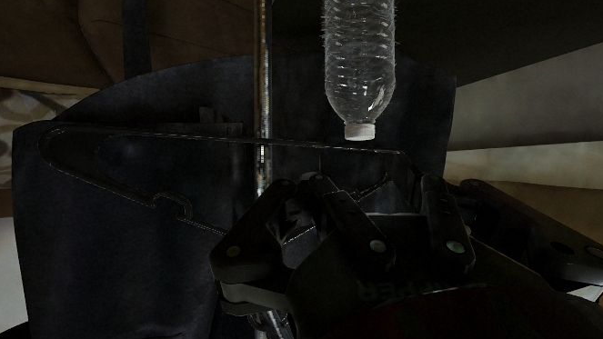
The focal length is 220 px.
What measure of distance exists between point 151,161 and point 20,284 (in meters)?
1.466

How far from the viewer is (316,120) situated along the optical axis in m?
0.400

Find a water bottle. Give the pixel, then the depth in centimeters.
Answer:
(347,37), 17.6 centimeters

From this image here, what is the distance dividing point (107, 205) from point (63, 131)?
3.50 inches

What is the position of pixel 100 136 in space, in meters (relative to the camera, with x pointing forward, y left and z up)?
(0.226, 0.192, 0.032)

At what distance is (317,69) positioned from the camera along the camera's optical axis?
38.7 cm

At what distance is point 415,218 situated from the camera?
0.092 meters

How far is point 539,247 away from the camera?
73 millimetres

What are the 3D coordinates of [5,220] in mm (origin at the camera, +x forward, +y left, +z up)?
(1091, 1307, -223)

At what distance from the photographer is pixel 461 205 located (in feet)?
0.365

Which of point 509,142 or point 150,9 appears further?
point 509,142

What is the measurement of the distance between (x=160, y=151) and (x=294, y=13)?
263 millimetres

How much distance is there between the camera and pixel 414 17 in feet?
1.025

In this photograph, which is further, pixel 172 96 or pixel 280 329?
pixel 172 96

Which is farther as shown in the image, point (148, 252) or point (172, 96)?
point (172, 96)

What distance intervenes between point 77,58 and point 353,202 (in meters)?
0.647

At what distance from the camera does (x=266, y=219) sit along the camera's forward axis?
3.66 inches

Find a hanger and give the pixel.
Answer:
(66, 154)

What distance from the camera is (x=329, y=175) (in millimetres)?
130

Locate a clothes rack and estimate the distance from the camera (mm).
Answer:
(263, 67), 290 mm
